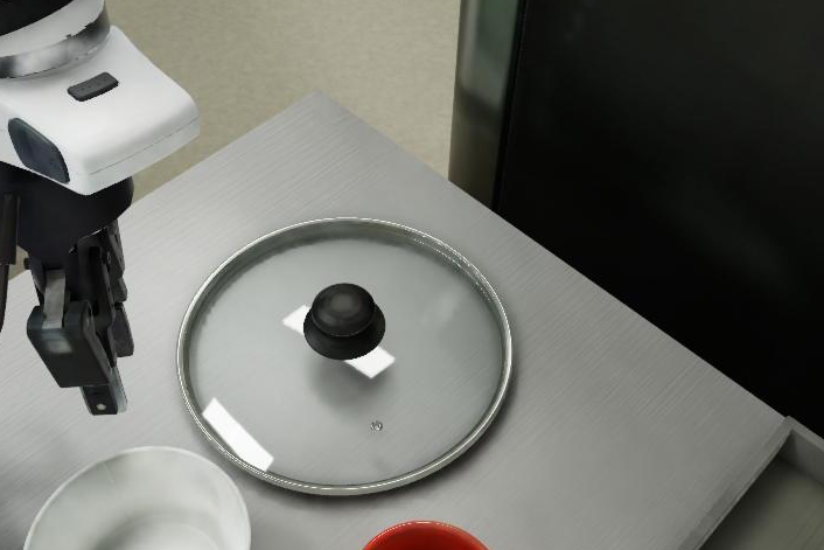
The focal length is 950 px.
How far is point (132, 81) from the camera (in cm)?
40.1
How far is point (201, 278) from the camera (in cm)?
74.8
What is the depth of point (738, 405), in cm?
69.9
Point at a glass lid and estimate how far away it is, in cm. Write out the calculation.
Location: (362, 377)
Endpoints: (175, 356), (513, 356)
Size in the image = 513 − 175 = 338 px
Real size ≈ 24.7 cm
Depth = focal length × real size / size in the image = 950 × 24.7 / 338 = 69.4 cm
